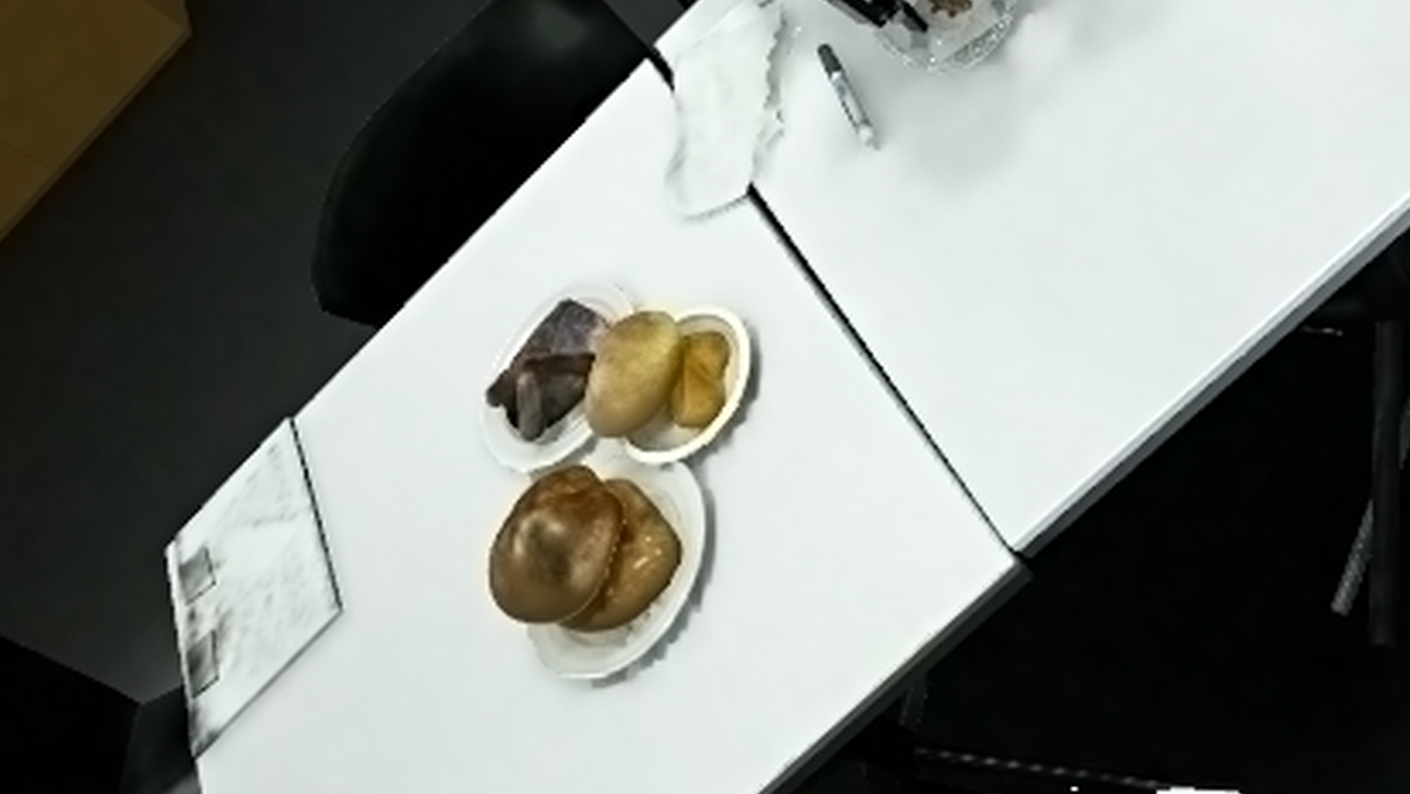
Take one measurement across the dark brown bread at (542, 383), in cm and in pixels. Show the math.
Physical size ≈ 12.6 cm
Endpoints: (511, 423), (599, 314)
Size in pixels = sqrt((599 - 511)^2 + (423 - 314)^2) = 140 px
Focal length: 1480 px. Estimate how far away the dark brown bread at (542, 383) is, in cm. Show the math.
Distance from the camera = focal length * physical size / size in pixels = 1480 * 12.6 / 140 = 133.2 cm
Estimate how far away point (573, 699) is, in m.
1.14
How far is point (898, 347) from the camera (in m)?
1.12
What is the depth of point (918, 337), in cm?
111.1
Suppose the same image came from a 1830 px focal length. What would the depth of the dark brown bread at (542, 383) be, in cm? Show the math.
Distance from the camera = focal length * physical size / size in pixels = 1830 * 12.6 / 140 = 164.7 cm
